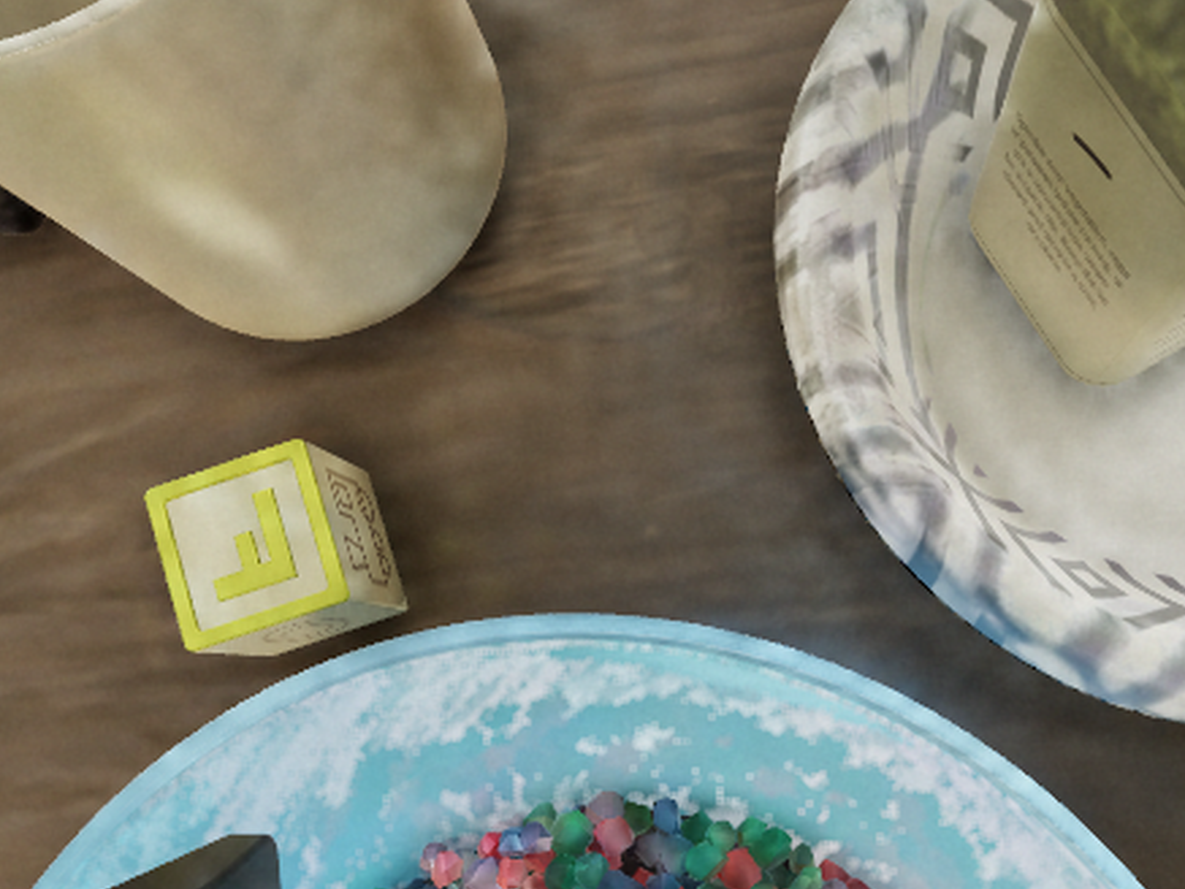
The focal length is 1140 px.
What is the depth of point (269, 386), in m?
0.225
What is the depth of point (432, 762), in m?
0.171
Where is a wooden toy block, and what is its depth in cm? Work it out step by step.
Position in the image: (313, 519)
Edge pixels: (168, 586), (379, 515)
Span in pixels = √((379 − 168)² + (586 − 515)²) = 223 px
True span ≈ 4.0 cm
Depth = focal length × true span ÷ span in pixels = 1140 × 4.0 ÷ 223 = 20.4 cm
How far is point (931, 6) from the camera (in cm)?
18.3
